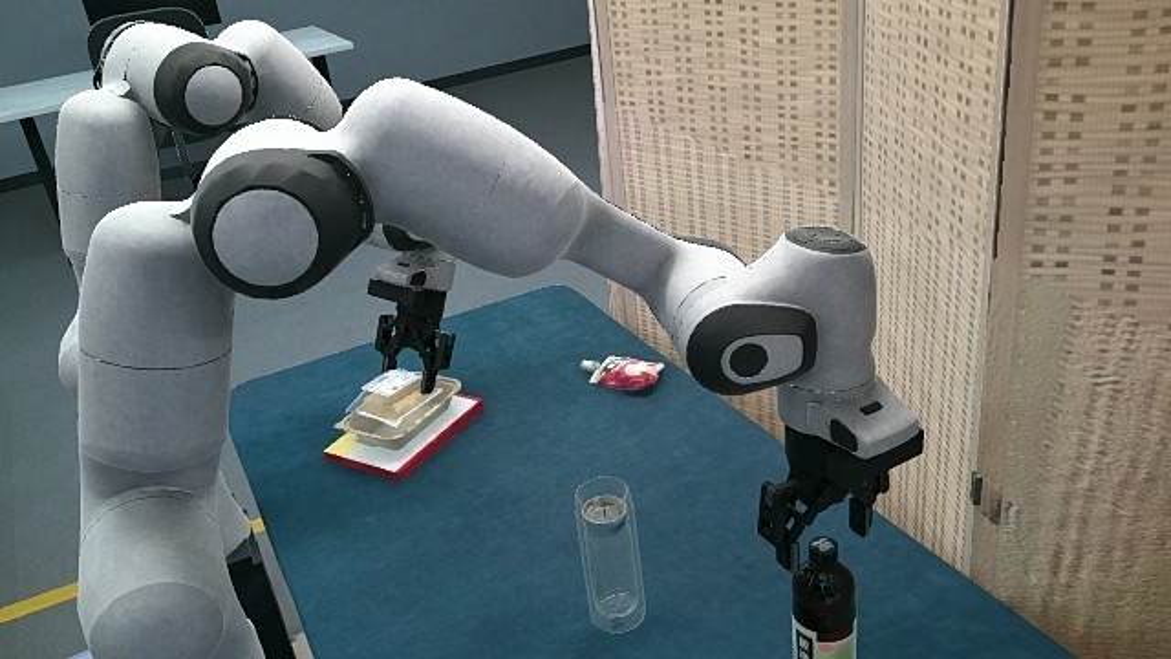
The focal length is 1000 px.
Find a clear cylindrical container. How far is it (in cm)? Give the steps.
Position in the image: (619, 568)
Endpoints: (600, 475), (619, 633)
Size in pixels = sqrt((619 - 600)**2 + (633 - 475)**2) = 159 px
True size ~ 19.1 cm
Distance = focal length * true size / size in pixels = 1000 * 19.1 / 159 = 120.1 cm
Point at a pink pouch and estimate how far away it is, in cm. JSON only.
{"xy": [641, 374], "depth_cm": 163.7}
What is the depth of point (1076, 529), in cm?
114.3
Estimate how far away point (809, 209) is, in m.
1.589
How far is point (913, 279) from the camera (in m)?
1.299
